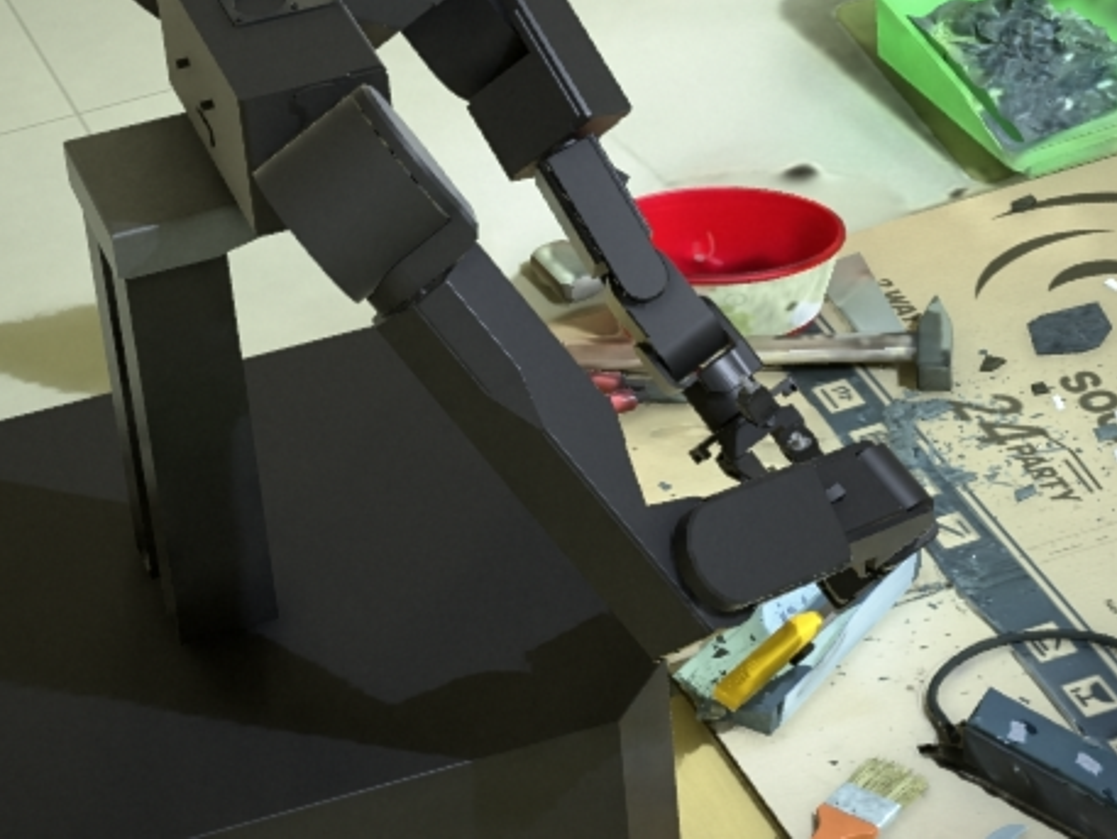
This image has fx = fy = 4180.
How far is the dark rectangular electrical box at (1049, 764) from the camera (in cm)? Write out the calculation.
True size ≈ 6.8 cm
Opposite edges: (1030, 804), (1067, 729)
Size in pixels = sqrt((1067 - 1030)^2 + (804 - 729)^2) = 84 px
Depth = focal length * true size / size in pixels = 4180 * 6.8 / 84 = 338.4 cm
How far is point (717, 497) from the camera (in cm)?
301.3
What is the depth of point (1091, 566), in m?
3.633
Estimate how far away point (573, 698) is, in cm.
317.7
